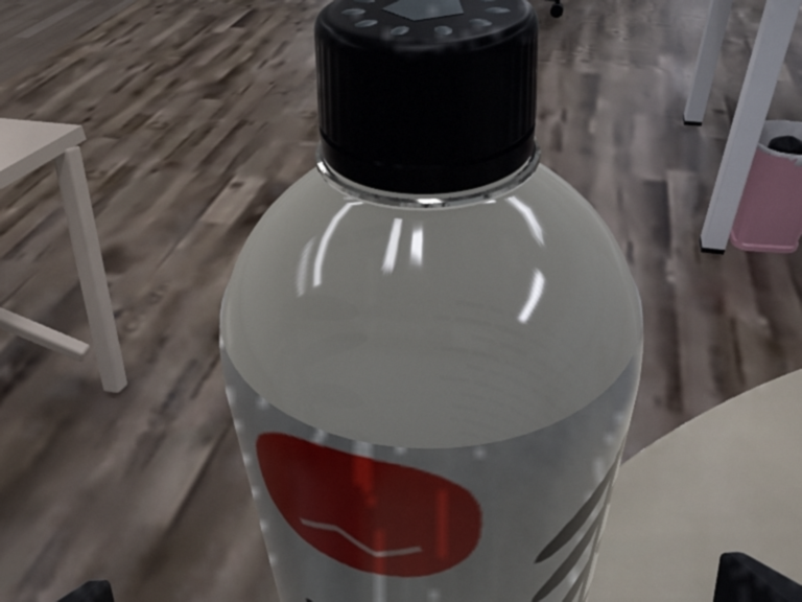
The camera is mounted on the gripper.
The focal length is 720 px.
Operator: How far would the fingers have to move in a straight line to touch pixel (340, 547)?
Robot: 1.4 centimeters.
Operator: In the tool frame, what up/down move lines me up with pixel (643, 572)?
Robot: Down 11.7 centimeters.
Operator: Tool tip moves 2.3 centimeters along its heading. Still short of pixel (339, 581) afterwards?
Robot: No.
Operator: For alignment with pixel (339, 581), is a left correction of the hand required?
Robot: Yes.
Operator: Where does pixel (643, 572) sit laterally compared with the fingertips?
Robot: Right 9.1 centimeters.
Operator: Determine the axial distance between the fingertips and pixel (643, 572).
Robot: 13.5 centimeters.
